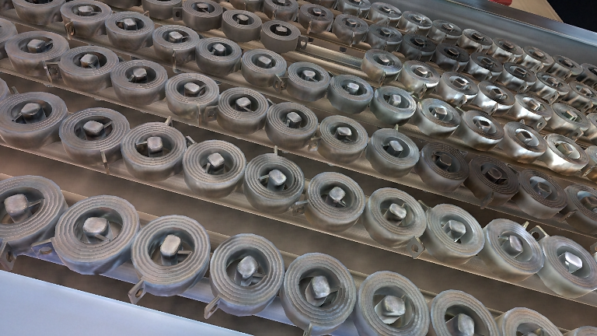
What's the 3D distance the grey metal spiral spring at (33, 53) to the grey spiral spring at (277, 36)? Answer in cm. Just the number.
10.7
Jaw opening for the grey spiral spring at (277, 36)? Answer in cm. Just the number.
2.6
Let me know the depth of the grey metal spiral spring at (33, 53). Answer in cm. Just the number.
14.2
Checking: how far is the grey spiral spring at (277, 36) from my camera right now? Answer in cm. Just the number.
18.7
